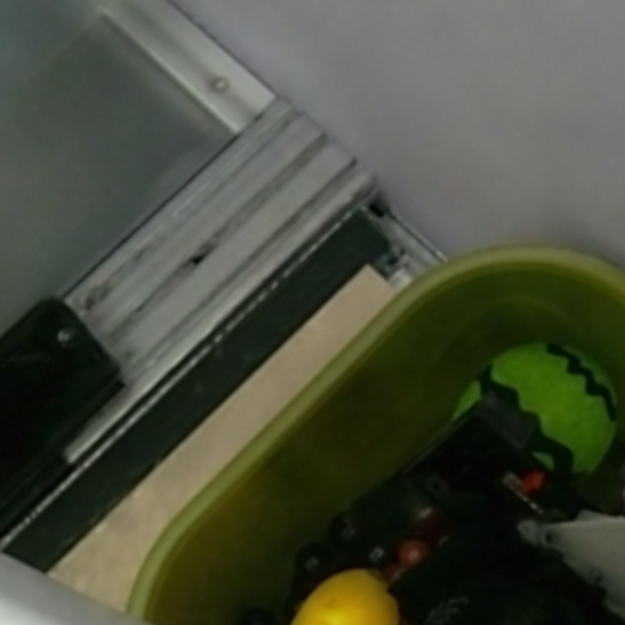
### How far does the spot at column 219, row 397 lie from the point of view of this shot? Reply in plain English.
0.612 m.

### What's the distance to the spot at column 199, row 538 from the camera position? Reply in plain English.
The camera is 0.414 m from the spot at column 199, row 538.

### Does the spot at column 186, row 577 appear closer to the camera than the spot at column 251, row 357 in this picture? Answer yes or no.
Yes

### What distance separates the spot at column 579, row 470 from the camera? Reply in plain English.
Roughly 0.436 m from the viewpoint.

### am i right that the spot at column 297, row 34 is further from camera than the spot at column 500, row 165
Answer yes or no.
Yes

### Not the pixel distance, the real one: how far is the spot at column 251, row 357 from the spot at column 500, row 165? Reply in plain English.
It comes to 0.242 m.

